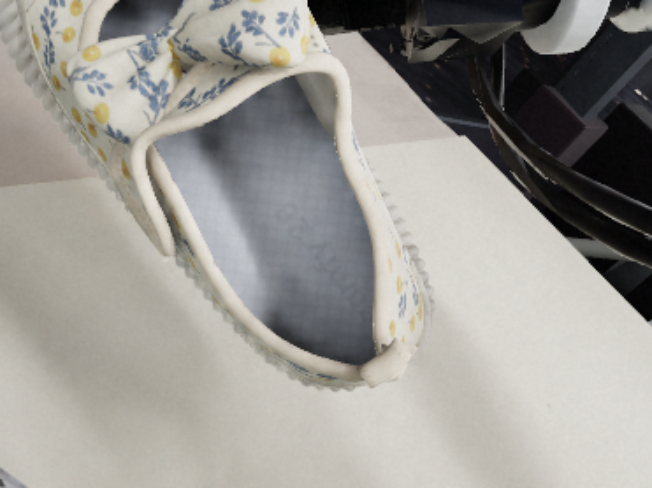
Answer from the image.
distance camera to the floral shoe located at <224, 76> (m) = 0.165
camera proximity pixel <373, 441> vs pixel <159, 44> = pixel <159, 44>
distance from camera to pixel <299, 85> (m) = 0.224
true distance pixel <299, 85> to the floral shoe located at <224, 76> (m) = 0.062
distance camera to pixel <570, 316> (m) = 0.615
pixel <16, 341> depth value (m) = 0.300
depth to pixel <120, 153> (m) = 0.179
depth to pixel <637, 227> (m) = 0.156
